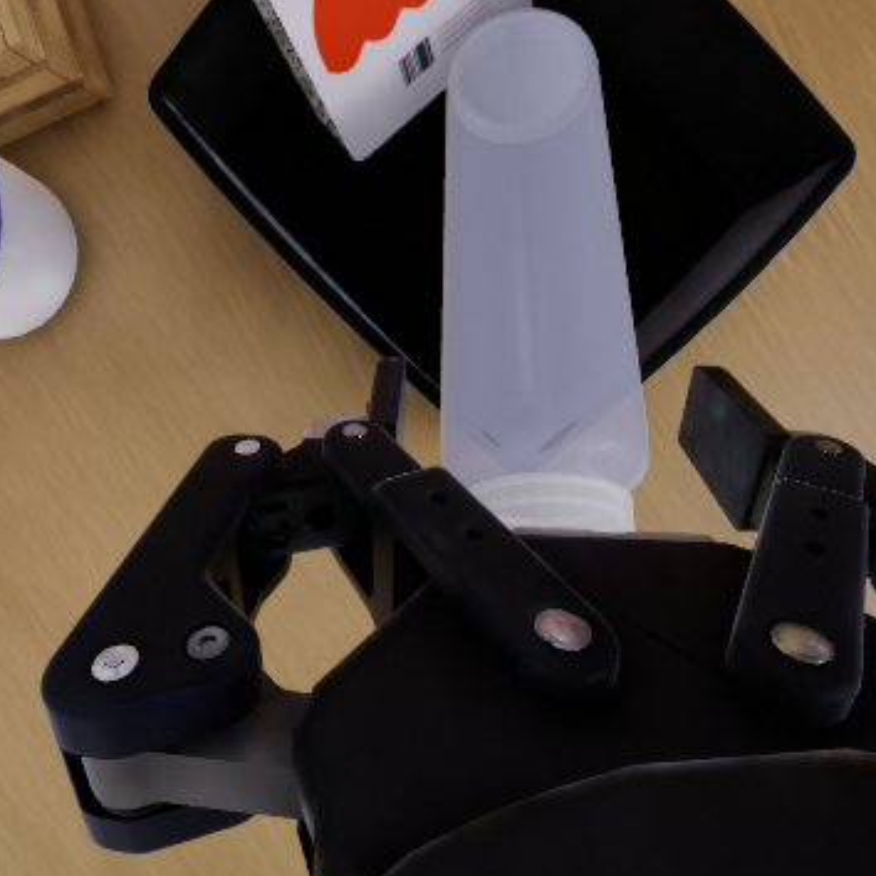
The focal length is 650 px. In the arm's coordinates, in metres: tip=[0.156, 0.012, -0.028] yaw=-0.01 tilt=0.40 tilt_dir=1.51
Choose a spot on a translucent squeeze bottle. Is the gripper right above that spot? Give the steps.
Translucent squeeze bottle: pixel (540, 144)
Going straight down, the gripper lands at: (519, 381)
Offset right in the picture ≈ 0.000 m
Offset up in the picture ≈ 0.065 m
Picture right, in the arm's axes = (cos(yaw), sin(yaw)) = (cos(-0.01), sin(-0.01)) = (1.000, -0.010)
Picture up, in the arm's axes = (-sin(yaw), cos(yaw)) = (0.010, 1.000)
Move = offset right × picture right + offset up × picture up = 0.000 × (1.000, -0.010) + 0.065 × (0.010, 1.000) = (0.001, 0.065) m
Goal = tip + move = (0.156, 0.012) + (0.001, 0.065) = (0.157, 0.077) m
Distance to move = √(0.001² + 0.065²) = 0.065 m
Lined up (within 0.02 m)? 0.065 ≥ 0.02, so no
